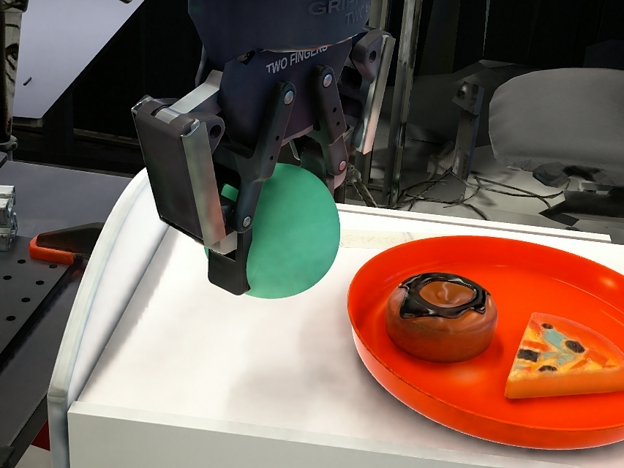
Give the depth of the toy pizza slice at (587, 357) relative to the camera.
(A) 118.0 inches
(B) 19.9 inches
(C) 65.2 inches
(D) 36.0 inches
B
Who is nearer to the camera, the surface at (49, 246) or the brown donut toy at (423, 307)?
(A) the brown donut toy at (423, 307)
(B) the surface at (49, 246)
A
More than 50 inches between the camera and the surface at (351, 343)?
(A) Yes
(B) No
B
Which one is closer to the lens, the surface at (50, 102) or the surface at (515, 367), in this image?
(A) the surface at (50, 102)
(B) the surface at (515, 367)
B
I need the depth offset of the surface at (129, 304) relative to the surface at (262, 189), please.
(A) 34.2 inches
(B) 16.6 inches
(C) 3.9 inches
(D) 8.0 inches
C
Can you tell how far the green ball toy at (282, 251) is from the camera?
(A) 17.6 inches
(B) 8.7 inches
A
